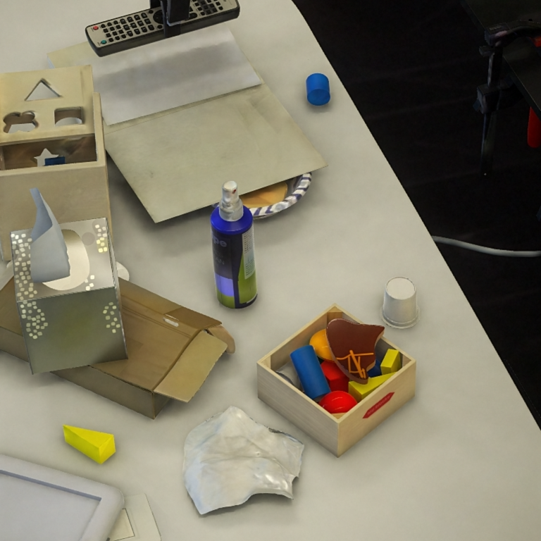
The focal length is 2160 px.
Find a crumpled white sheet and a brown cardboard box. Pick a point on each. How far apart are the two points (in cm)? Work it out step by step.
Crumpled white sheet: pixel (216, 468), depth ≈ 243.9 cm
Brown cardboard box: pixel (150, 369), depth ≈ 249.0 cm
Gap in the image plane ≈ 13.5 cm
Depth gap = 249.0 - 243.9 = 5.1 cm
Total distance = √(gap in the image plane² + depth gap²) = √(13.5² + 5.1²) = 14.4 cm
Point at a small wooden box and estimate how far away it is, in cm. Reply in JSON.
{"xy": [380, 401], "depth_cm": 246.6}
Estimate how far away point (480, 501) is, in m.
2.42
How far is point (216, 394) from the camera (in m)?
2.53
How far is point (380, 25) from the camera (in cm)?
417.7
